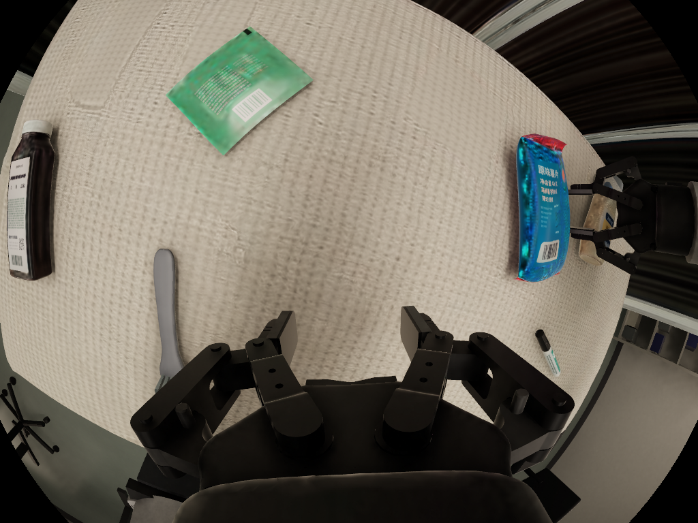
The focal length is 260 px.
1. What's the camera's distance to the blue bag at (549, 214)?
8.5 inches from the camera.
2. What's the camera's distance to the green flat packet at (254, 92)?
6.8 inches from the camera.
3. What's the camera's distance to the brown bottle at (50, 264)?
5.6 inches from the camera.
